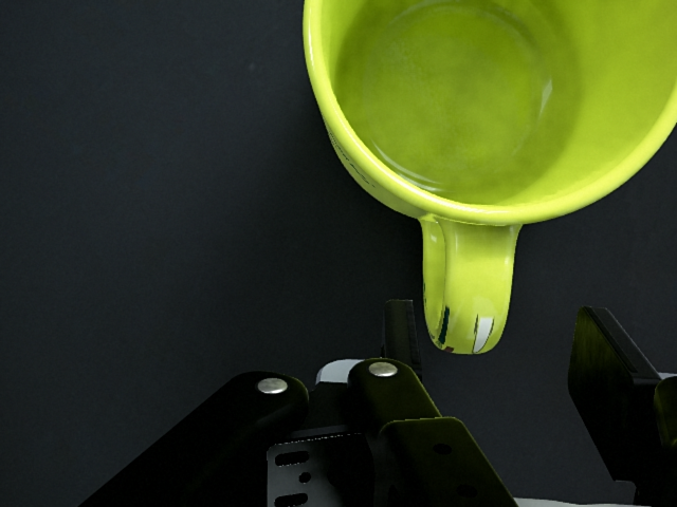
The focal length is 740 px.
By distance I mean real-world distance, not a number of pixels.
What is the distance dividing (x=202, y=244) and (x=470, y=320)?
116 millimetres

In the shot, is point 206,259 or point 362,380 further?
point 206,259

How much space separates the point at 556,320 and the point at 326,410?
15.2 cm

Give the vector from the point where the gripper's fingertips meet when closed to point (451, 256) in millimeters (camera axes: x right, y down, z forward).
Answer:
(-9, -19, 0)

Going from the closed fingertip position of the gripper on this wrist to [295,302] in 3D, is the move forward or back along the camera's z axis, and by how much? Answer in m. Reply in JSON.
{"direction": "forward", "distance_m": 0.086}

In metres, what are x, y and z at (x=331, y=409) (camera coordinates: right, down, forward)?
(-0.001, 0.026, 0.125)

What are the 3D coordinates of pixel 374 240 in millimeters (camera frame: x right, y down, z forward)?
(13, -5, 256)

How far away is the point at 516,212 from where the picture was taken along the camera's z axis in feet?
0.52

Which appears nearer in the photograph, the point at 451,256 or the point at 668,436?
the point at 668,436

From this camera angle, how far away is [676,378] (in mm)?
127

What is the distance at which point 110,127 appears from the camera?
25.7 cm

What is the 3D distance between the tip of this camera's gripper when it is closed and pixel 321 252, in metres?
0.10

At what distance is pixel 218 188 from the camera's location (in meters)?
0.26

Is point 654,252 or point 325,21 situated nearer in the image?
point 325,21

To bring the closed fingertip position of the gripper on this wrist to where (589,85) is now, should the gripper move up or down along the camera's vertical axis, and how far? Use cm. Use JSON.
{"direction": "up", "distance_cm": 7.1}

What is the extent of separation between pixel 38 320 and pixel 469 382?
15.3 cm

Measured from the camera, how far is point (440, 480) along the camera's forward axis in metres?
0.09

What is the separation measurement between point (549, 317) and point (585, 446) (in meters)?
0.05

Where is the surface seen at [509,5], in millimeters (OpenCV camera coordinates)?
(56, -81, 240)

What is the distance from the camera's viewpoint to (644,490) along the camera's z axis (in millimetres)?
129

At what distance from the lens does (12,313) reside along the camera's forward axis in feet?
0.86

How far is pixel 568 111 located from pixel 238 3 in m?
0.12

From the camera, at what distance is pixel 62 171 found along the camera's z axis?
25.8cm

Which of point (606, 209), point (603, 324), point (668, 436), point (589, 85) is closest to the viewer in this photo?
point (668, 436)

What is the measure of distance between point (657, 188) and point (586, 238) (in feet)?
0.10

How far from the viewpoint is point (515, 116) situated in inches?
9.61

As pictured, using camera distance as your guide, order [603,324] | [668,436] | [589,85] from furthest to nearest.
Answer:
[589,85]
[603,324]
[668,436]
